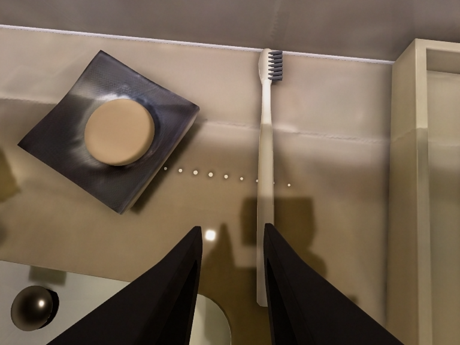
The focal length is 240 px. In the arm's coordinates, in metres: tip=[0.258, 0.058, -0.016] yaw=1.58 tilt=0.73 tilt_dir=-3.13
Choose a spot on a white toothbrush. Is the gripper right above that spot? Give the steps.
White toothbrush: at (266, 183)
Spot straight below the gripper: (235, 232)
Gap right in the picture ≈ 0.021 m
Gap up in the picture ≈ 0.034 m
Picture right, in the arm's axes = (cos(yaw), sin(yaw)) = (cos(1.58), sin(1.58)) = (-0.009, 1.000)
Picture up, in the arm's axes = (-sin(yaw), cos(yaw)) = (-1.000, -0.009)
Move = gap right × picture right + gap up × picture up = 0.021 × (-0.009, 1.000) + 0.034 × (-1.000, -0.009) = (-0.034, 0.021) m
Target = tip + move = (0.258, 0.058) + (-0.034, 0.021) = (0.224, 0.079) m
Distance to move = √((-0.034)² + 0.021²) = 0.040 m
Lined up (within 0.02 m)? 0.040 ≥ 0.02, so no
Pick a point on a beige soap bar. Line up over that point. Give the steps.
Beige soap bar: at (122, 122)
Spot straight below the gripper: (235, 232)
Gap right in the picture ≈ -0.077 m
Gap up in the picture ≈ 0.072 m
Picture right, in the arm's axes = (cos(yaw), sin(yaw)) = (cos(1.58), sin(1.58)) = (-0.009, 1.000)
Picture up, in the arm's axes = (-sin(yaw), cos(yaw)) = (-1.000, -0.009)
Move = gap right × picture right + gap up × picture up = -0.077 × (-0.009, 1.000) + 0.072 × (-1.000, -0.009) = (-0.071, -0.078) m
Target = tip + move = (0.258, 0.058) + (-0.071, -0.078) = (0.187, -0.020) m
Distance to move = √((-0.071)² + (-0.078)²) = 0.105 m
Already lined up (within 0.02 m)? 0.105 ≥ 0.02, so no
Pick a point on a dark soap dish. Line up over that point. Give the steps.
Dark soap dish: at (66, 131)
Spot straight below the gripper: (235, 232)
Gap right in the picture ≈ -0.120 m
Gap up in the picture ≈ 0.068 m
Picture right, in the arm's axes = (cos(yaw), sin(yaw)) = (cos(1.58), sin(1.58)) = (-0.009, 1.000)
Picture up, in the arm's axes = (-sin(yaw), cos(yaw)) = (-1.000, -0.009)
Move = gap right × picture right + gap up × picture up = -0.120 × (-0.009, 1.000) + 0.068 × (-1.000, -0.009) = (-0.067, -0.121) m
Target = tip + move = (0.258, 0.058) + (-0.067, -0.121) = (0.191, -0.063) m
Distance to move = √((-0.067)² + (-0.121)²) = 0.138 m
Already lined up (within 0.02 m)? 0.138 ≥ 0.02, so no
